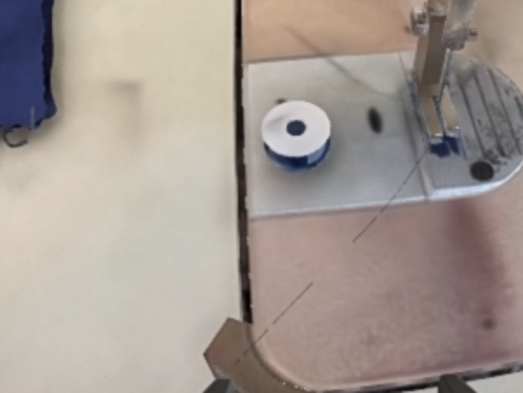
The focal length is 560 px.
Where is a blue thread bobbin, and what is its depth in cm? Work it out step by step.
Location: (294, 127)
Edges: (295, 101), (295, 171)
Apparent span = 171 − 101 = 70 px
Actual span ≈ 2.2 cm
Depth = focal length × actual span / apparent span = 560 × 2.2 / 70 = 17.6 cm
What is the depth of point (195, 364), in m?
0.137
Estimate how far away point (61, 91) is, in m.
0.191
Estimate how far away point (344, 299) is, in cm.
14.9
